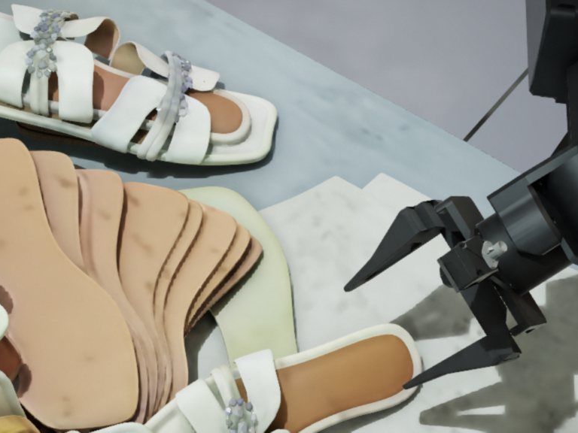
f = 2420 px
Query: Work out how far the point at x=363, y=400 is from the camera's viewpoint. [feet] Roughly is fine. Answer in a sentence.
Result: The distance from the camera to the point at x=363, y=400 is 5 feet.
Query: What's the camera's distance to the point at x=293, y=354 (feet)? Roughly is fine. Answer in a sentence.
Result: From the viewpoint of this photo, the point at x=293, y=354 is 6 feet away.
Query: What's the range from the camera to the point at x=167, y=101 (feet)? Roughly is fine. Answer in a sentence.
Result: From the viewpoint of this photo, the point at x=167, y=101 is 6 feet away.
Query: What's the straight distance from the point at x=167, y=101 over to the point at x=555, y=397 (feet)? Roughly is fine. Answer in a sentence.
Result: The 3D distance between the point at x=167, y=101 and the point at x=555, y=397 comes to 1 foot.
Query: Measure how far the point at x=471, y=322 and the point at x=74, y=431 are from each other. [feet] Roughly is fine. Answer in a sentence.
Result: The actual distance between the point at x=471, y=322 and the point at x=74, y=431 is close to 1 foot.
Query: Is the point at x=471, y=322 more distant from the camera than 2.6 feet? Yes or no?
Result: yes
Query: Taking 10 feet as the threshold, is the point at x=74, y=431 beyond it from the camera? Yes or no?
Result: no
